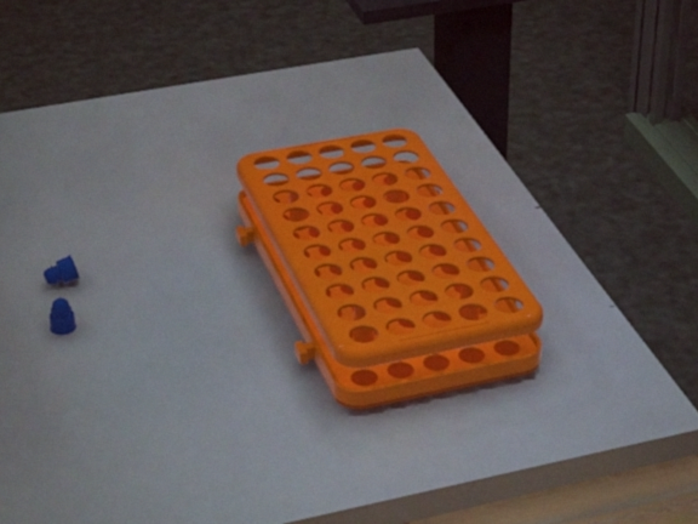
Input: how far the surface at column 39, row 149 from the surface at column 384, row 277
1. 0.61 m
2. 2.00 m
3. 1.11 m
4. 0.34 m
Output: 4. 0.34 m
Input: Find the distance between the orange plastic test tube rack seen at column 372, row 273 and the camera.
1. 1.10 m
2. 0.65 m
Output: 1. 1.10 m
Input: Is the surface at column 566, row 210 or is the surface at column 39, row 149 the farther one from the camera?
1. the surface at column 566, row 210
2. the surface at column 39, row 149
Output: 1. the surface at column 566, row 210
